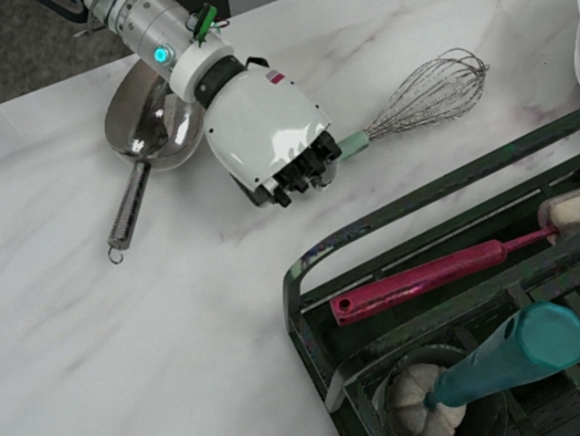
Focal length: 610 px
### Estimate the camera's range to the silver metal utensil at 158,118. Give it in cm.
68.4

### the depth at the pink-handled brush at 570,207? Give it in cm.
50.4

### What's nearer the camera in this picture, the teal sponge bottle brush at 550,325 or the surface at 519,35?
teal sponge bottle brush at 550,325

